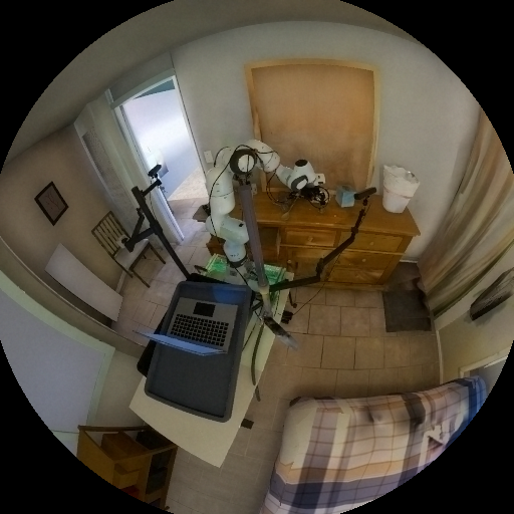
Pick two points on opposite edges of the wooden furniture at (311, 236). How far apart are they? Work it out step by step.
Real size ≈ 38.7 cm
Opposite edges: (285, 235), (335, 238)
Apparent size = sqrt((335 - 285)^2 + (238 - 235)^2) = 50 px
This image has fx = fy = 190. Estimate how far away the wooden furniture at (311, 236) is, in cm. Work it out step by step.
Distance = focal length * real size / apparent size = 190 * 38.7 / 50 = 147.1 cm
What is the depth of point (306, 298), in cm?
178.4
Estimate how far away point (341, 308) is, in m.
1.648
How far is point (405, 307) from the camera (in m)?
1.481
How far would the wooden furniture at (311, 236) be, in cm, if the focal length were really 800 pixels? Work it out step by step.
Distance = focal length * real size / apparent size = 800 * 38.7 / 50 = 619.2 cm
